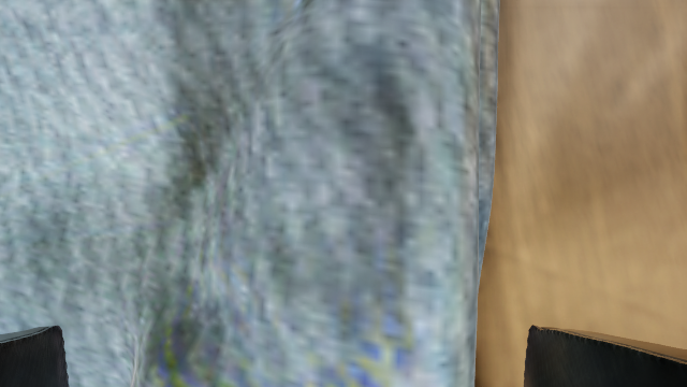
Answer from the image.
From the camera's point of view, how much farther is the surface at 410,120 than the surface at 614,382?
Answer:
0.9 inches
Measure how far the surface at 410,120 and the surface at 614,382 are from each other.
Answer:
1.7 inches
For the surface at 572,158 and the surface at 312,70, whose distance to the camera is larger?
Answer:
the surface at 572,158
